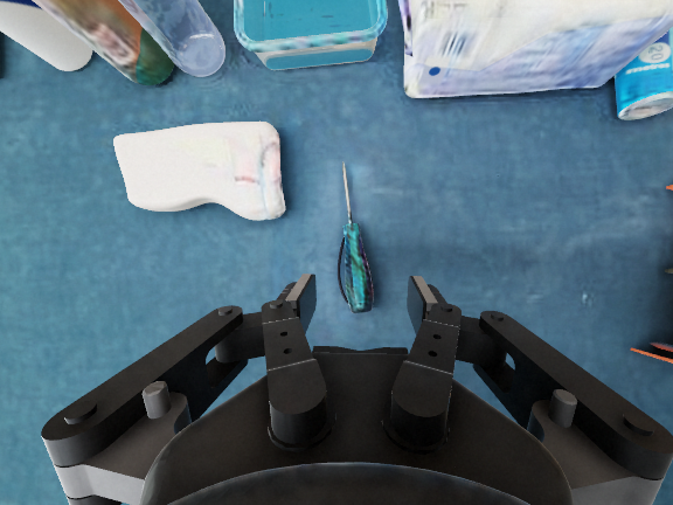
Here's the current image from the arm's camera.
The estimated distance from the clear blue plastic food box located at column 346, row 50 to pixel column 286, row 267 is 0.231 m.
In camera coordinates, pixel column 134, row 322 has a depth of 0.306 m.
In this image, the depth of pixel column 386, row 96 is roughly 0.286 m.
From the camera's viewpoint, the farther of pixel column 35, row 490 and the clear water bottle located at column 189, row 37 is pixel column 35, row 490.
